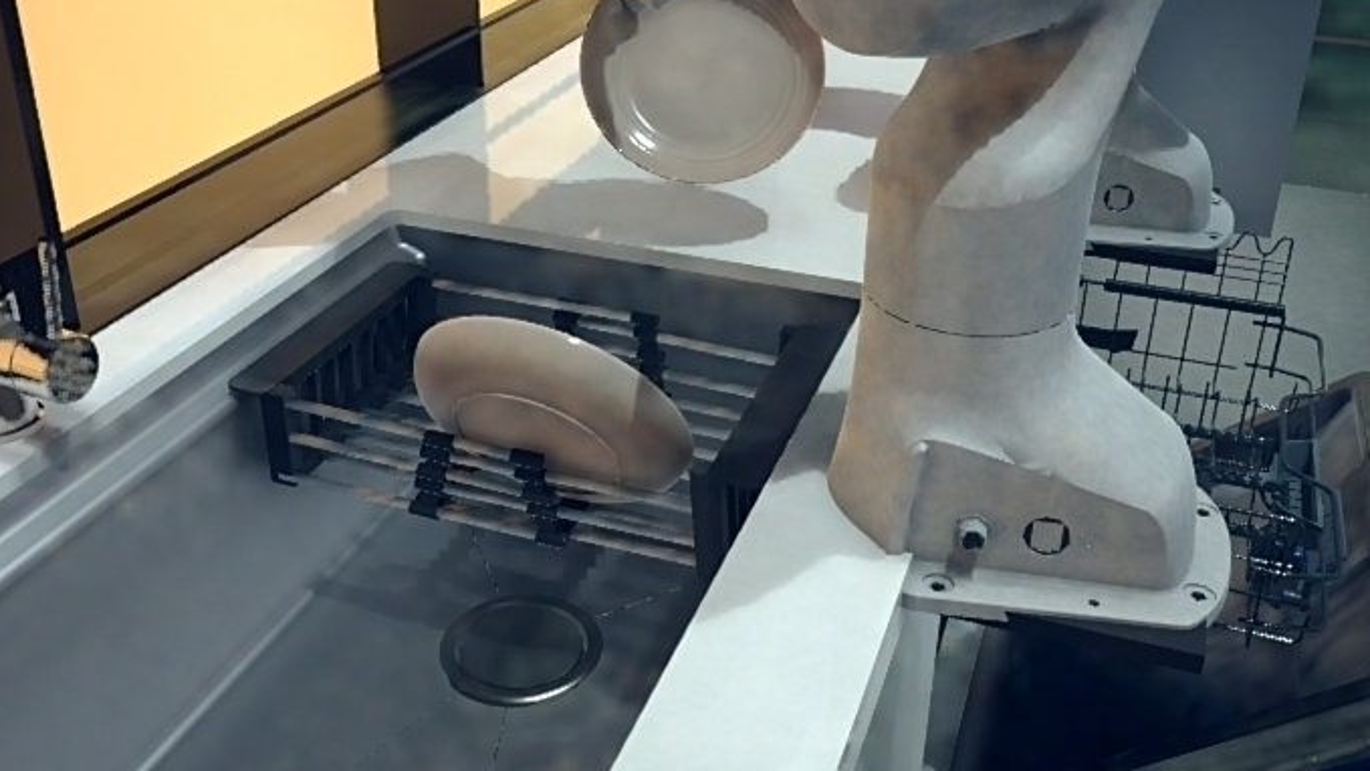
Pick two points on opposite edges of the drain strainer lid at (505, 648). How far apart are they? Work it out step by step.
Actual span ≈ 8.8 cm
Edges: (460, 648), (582, 648)
Span in the image = 582 - 460 = 122 px
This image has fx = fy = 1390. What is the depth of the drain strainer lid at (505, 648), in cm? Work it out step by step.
Depth = focal length · actual span / span in the image = 1390 · 8.8 / 122 = 100.3 cm
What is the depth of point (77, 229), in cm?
93.7
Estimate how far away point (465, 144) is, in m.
1.29
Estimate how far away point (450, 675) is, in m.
0.98
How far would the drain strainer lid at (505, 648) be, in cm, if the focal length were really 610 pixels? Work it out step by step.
Depth = focal length · actual span / span in the image = 610 · 8.8 / 122 = 44.0 cm
